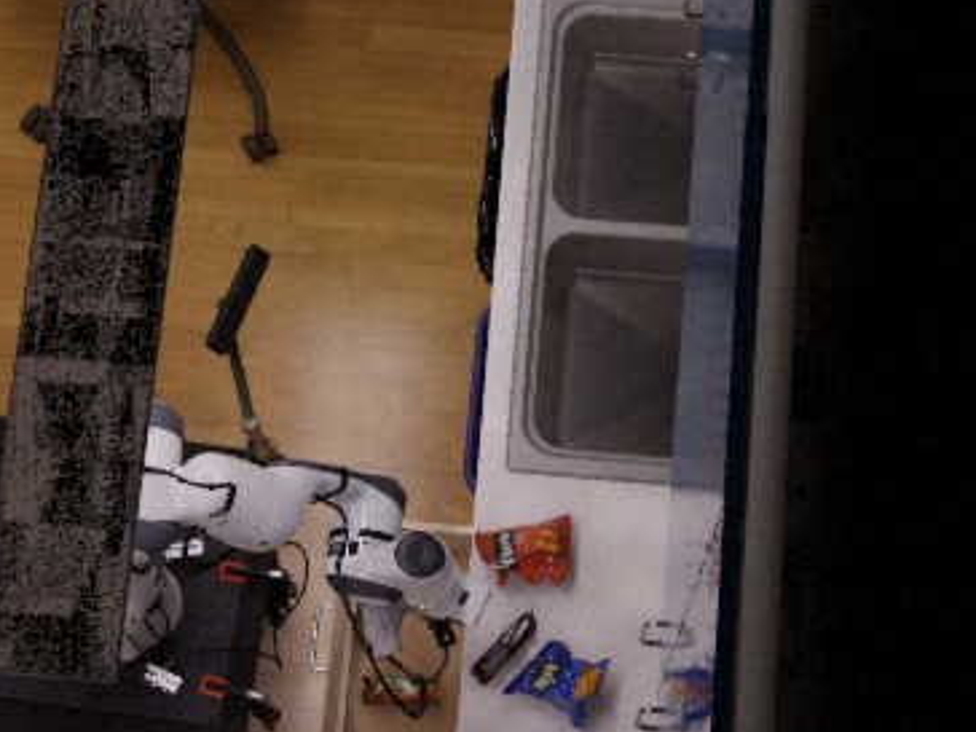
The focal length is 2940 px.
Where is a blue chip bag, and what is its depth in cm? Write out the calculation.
Location: (567, 682)
Edge pixels: (528, 662), (593, 694)
Size in the image = sqrt((593 - 528)^2 + (694 - 662)^2) = 72 px
Physical size ≈ 11.0 cm
Depth = focal length * physical size / size in the image = 2940 * 11.0 / 72 = 449.2 cm
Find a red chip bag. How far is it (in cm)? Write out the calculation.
Location: (545, 561)
Edge pixels: (480, 554), (568, 550)
Size in the image = sqrt((568 - 480)^2 + (554 - 550)^2) = 88 px
Physical size ≈ 13.1 cm
Depth = focal length * physical size / size in the image = 2940 * 13.1 / 88 = 437.7 cm
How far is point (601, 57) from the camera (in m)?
4.831
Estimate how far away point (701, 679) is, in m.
3.100
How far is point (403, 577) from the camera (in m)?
4.012
